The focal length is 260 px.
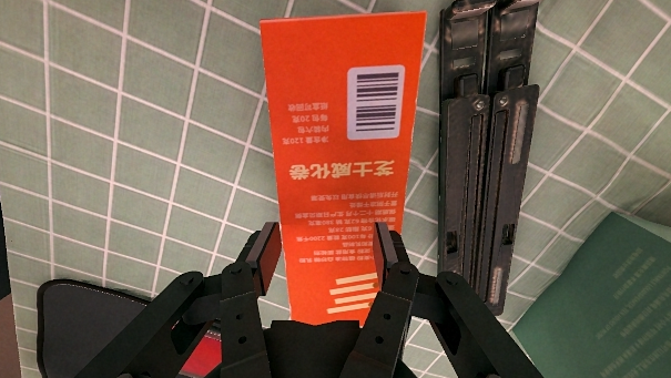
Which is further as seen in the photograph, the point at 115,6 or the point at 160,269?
the point at 160,269

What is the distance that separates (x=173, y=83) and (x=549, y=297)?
38.1 cm

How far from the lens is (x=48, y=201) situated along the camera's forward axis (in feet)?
0.763

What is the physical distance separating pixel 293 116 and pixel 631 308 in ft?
0.930

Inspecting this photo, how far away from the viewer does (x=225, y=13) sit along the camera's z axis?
172 millimetres

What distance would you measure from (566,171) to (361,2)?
202mm

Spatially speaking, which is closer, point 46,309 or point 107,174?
point 107,174

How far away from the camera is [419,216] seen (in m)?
0.229

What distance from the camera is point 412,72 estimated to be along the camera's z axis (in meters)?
0.138

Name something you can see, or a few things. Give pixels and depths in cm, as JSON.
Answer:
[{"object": "black folded laptop stand", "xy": [479, 163], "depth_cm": 19.2}]

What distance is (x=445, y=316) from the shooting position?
0.107m

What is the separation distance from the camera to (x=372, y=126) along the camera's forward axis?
0.150 meters

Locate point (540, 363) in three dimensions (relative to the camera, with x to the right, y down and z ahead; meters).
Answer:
(0.199, 0.168, 0.247)

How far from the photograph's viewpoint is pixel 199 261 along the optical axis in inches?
10.09

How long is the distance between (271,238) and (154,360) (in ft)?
0.215

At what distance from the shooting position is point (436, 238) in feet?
0.783

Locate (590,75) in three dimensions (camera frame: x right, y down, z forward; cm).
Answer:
(17.8, -7.9, 17.9)
